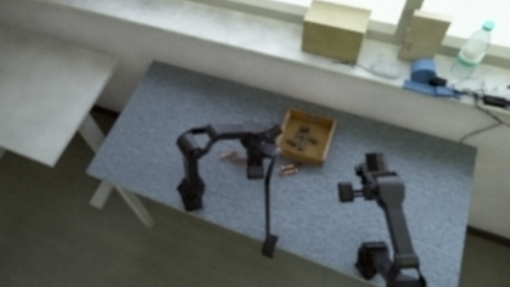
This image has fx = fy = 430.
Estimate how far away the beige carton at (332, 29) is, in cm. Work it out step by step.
Physical size ≈ 20.2 cm
Edges: (303, 23), (364, 37)
Size in pixels = sqrt((364 - 303)^2 + (37 - 23)^2) = 63 px
Depth = focal length * physical size / size in pixels = 430 * 20.2 / 63 = 137.9 cm
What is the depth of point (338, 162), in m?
1.595
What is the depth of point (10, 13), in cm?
218.4
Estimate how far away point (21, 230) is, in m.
2.430
